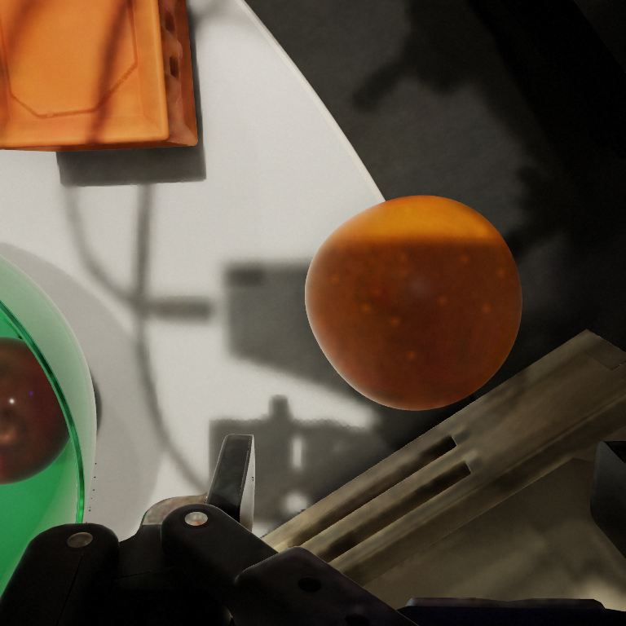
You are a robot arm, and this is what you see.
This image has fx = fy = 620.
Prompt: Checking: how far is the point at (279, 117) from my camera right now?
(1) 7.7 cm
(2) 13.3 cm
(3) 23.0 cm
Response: 3

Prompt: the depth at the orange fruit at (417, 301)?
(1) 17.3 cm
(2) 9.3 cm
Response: 1

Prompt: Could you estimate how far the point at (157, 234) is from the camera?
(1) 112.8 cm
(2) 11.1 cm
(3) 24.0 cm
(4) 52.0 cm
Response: 3

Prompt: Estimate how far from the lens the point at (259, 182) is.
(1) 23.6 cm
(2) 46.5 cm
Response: 1

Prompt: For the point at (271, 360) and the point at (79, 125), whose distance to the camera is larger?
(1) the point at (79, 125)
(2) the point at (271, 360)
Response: 2

